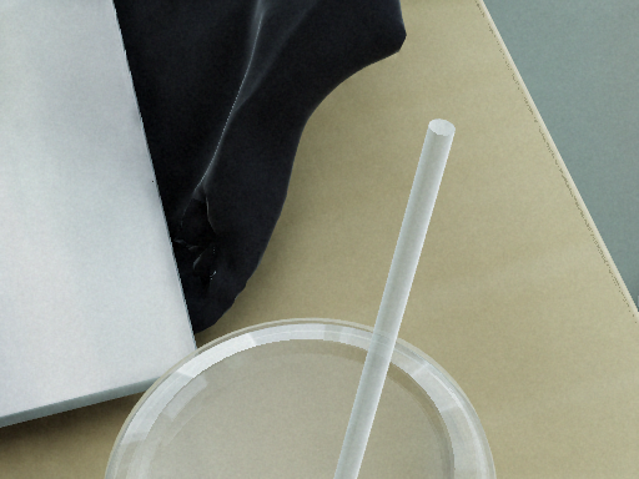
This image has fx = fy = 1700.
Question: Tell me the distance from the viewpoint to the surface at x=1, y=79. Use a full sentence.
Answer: Along the camera's viewing axis, the surface at x=1, y=79 is 639 millimetres out.

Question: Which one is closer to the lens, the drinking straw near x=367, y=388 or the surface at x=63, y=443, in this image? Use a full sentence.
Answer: Between the drinking straw near x=367, y=388 and the surface at x=63, y=443, the one that comes first in depth is the drinking straw near x=367, y=388.

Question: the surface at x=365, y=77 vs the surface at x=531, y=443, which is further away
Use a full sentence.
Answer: Between the surface at x=531, y=443 and the surface at x=365, y=77, the one that lies farther from the camera is the surface at x=365, y=77.

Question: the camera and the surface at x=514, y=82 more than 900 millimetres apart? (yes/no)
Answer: no

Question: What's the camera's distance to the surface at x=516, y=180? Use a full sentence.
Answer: In this image, the depth of the surface at x=516, y=180 is roughly 611 millimetres.

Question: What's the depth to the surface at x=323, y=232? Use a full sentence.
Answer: Seen from the camera, the surface at x=323, y=232 lies at a depth of 607 millimetres.

